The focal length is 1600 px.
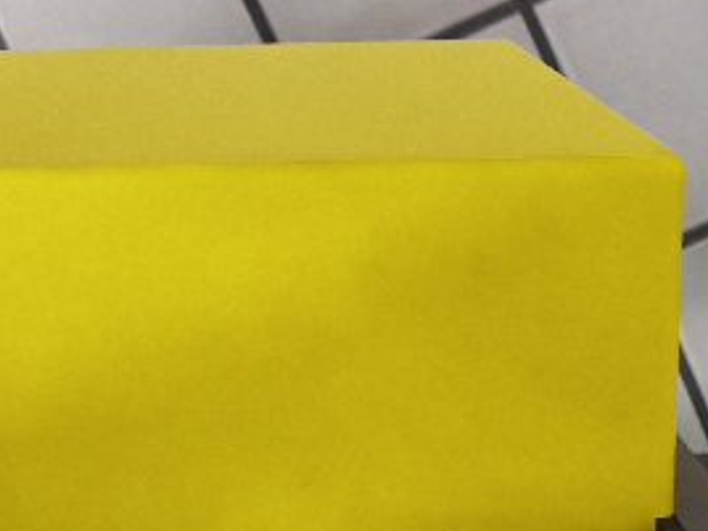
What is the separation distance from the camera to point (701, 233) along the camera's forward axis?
266 mm

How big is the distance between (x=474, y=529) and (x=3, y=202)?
0.04 m

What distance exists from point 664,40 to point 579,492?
0.14 metres

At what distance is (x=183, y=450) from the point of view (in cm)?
12.2

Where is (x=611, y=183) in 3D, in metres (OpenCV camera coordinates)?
(0.019, -0.006, 0.120)

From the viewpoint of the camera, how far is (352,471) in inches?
4.88

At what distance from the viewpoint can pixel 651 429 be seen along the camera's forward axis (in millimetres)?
125

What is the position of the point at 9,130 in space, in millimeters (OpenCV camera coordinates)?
(-29, -11, 131)

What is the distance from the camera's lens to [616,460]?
0.412ft

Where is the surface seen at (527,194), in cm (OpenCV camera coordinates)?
(1.3, -0.5, 12.0)

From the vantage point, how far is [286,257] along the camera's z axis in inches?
4.69

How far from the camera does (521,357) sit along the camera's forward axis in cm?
12.3

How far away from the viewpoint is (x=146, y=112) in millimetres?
139

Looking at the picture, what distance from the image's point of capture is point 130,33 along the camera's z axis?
0.814 feet
